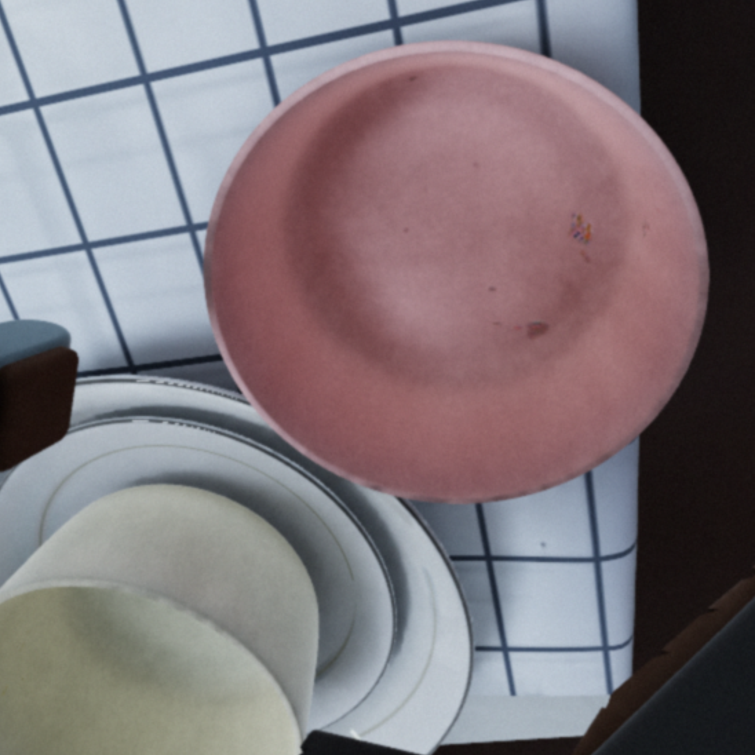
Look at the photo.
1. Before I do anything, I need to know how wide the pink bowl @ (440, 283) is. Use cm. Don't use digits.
Eleven centimetres.
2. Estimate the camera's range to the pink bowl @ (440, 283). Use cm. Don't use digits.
Twenty centimetres.
